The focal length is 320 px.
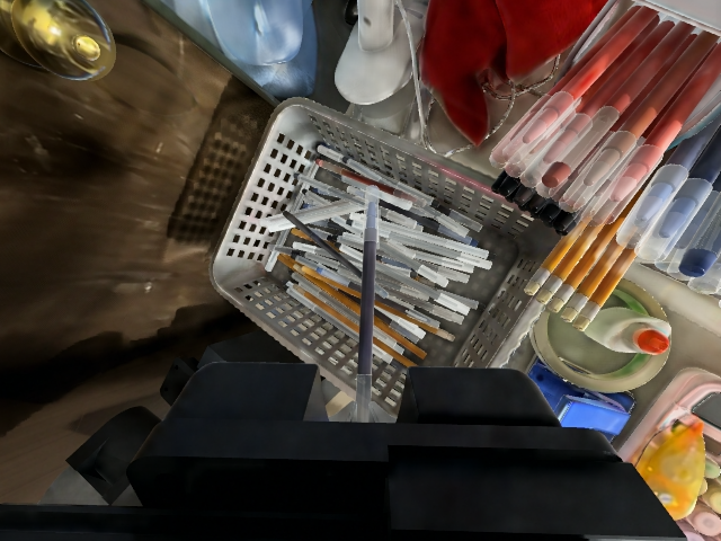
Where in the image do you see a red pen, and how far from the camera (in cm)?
[665, 50], 12.5 cm

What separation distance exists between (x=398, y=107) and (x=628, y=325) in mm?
276

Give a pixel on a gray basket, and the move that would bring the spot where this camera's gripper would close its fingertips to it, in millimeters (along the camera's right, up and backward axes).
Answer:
[539, 236], offset (145, 96, -103)

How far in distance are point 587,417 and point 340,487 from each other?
0.273 metres

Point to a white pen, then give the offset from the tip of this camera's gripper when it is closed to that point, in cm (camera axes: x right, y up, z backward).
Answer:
[430, 274], offset (6.7, 6.4, -15.1)

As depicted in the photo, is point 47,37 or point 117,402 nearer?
point 47,37

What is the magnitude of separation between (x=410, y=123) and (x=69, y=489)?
46.3cm

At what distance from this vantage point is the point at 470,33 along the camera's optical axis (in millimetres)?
247

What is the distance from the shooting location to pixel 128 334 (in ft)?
1.441

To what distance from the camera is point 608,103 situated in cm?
11.8

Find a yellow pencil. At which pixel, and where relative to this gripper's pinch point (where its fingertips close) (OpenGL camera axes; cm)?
(570, 256), offset (12.6, 7.6, -3.7)

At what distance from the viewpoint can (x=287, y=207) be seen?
0.375m

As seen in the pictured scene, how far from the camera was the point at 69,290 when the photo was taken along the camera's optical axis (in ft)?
1.110

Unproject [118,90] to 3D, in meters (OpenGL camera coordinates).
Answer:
(-0.214, 0.159, -0.279)

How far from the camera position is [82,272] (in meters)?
0.340

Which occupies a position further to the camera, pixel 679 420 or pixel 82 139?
pixel 82 139

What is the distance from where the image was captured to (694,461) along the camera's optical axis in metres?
0.230

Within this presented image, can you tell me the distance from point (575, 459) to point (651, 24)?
7.37 inches

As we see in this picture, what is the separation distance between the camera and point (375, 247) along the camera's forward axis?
17.1cm

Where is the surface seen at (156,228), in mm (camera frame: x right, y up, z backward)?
(-249, 51, -384)

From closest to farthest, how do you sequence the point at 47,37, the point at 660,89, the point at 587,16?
the point at 660,89
the point at 47,37
the point at 587,16

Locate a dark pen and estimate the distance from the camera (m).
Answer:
[362, 366], 0.156 m
